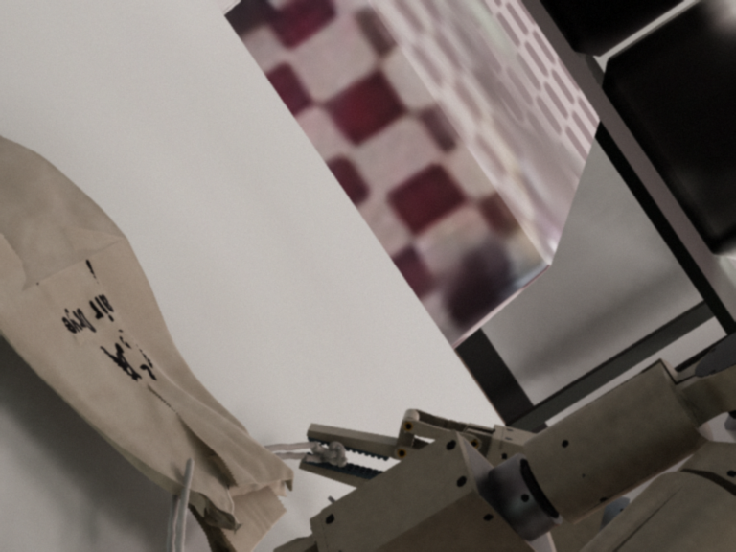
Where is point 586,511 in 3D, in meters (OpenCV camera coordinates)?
(0.096, 0.104, 1.021)

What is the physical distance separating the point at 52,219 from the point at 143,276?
0.09m

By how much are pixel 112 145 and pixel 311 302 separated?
27.1cm

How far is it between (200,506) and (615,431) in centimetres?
31.5

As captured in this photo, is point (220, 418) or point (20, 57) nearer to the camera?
point (220, 418)

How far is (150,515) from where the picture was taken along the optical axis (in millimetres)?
1296

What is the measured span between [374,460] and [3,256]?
550 mm

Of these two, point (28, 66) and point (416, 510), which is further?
point (28, 66)

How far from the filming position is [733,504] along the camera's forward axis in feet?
3.10

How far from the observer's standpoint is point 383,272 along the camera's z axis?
2067 mm

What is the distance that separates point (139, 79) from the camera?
1754 mm

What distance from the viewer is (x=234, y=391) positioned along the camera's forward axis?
1537mm

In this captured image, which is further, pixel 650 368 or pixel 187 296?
pixel 187 296

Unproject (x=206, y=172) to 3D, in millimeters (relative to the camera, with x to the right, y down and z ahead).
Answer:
(-124, -79, 1766)

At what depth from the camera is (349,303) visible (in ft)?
6.26

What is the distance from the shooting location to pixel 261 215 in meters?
1.83

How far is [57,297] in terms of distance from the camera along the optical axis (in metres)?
1.27
